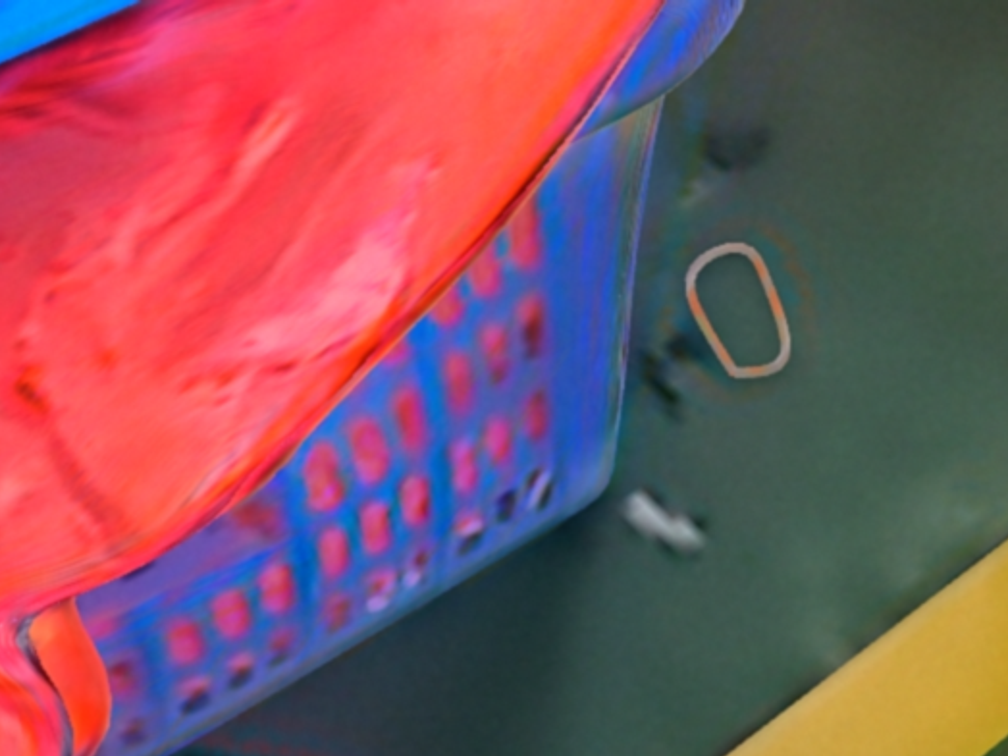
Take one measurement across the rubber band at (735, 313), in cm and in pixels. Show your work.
Real size ≈ 3.2 cm
Edges: (701, 331), (776, 294)
Size in pixels = √((776 − 701)² + (331 − 294)²) = 84 px
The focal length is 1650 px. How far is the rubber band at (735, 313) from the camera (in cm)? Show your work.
Distance from the camera = focal length × real size ÷ size in pixels = 1650 × 3.2 ÷ 84 = 62.9 cm
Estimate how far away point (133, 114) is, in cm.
28.1
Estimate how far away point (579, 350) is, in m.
0.465
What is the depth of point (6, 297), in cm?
26.8
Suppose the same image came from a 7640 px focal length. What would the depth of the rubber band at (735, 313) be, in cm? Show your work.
Distance from the camera = focal length × real size ÷ size in pixels = 7640 × 3.2 ÷ 84 = 291.0 cm
